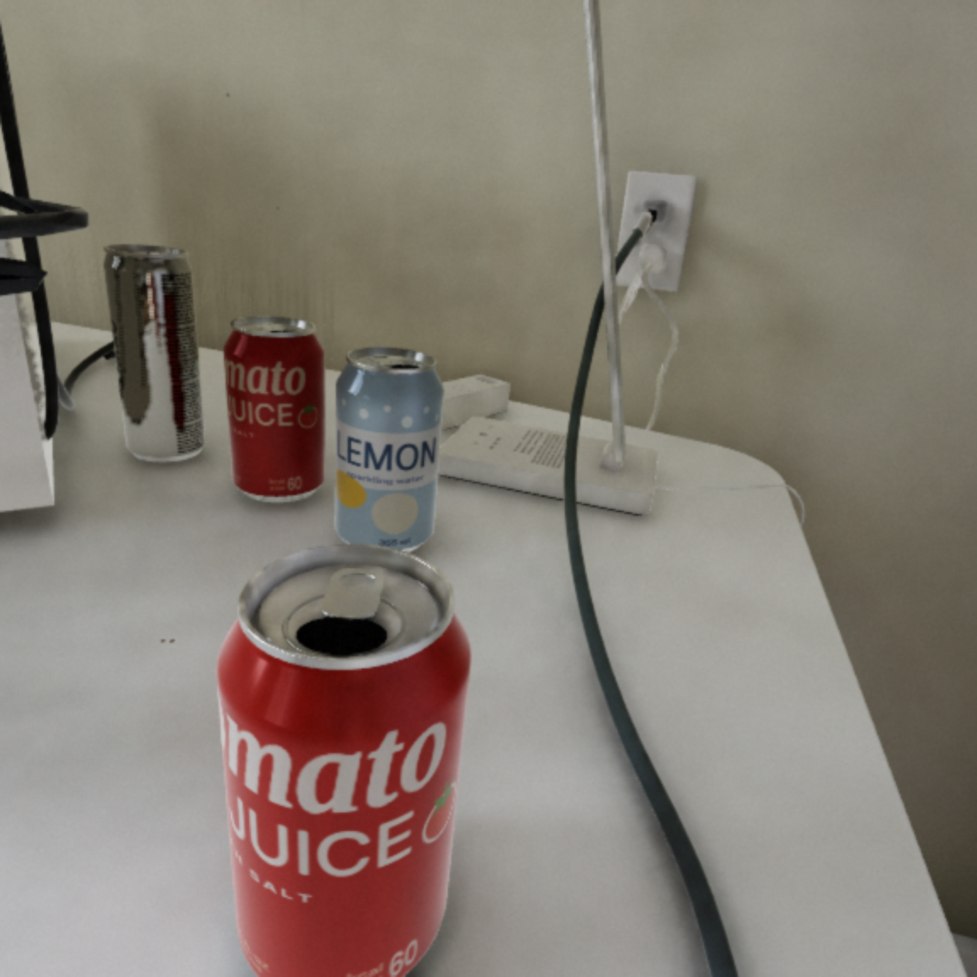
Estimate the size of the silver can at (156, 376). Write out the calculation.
Real size ~ 16.2 cm
Opposite edges: (146, 246), (164, 461)
Size in the image = sqrt((164 - 146)**2 + (461 - 246)**2) = 216 px
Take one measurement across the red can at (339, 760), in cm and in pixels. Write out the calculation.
Real size ~ 6.0 cm
Opposite edges: (224, 760), (461, 760)
Size in the image = 461 - 224 = 237 px
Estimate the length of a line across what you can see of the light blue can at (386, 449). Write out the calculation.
Real size ~ 6.3 cm
Opposite edges: (336, 449), (439, 450)
Size in the image = sqrt((439 - 336)**2 + (450 - 449)**2) = 103 px
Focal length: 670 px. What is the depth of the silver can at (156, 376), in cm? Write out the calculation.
Distance from the camera = focal length * real size / size in the image = 670 * 16.2 / 216 = 50.2 cm
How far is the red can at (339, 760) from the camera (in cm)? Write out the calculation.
Distance from the camera = focal length * real size / size in the image = 670 * 6.0 / 237 = 17.0 cm
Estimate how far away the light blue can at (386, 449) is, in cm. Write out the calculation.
Distance from the camera = focal length * real size / size in the image = 670 * 6.3 / 103 = 41.0 cm
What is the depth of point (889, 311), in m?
0.682
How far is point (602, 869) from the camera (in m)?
0.247
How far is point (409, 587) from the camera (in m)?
0.188
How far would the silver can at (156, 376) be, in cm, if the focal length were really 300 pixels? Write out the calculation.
Distance from the camera = focal length * real size / size in the image = 300 * 16.2 / 216 = 22.5 cm
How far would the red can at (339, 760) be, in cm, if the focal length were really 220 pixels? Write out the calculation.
Distance from the camera = focal length * real size / size in the image = 220 * 6.0 / 237 = 5.6 cm
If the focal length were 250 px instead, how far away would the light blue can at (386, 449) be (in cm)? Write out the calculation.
Distance from the camera = focal length * real size / size in the image = 250 * 6.3 / 103 = 15.3 cm
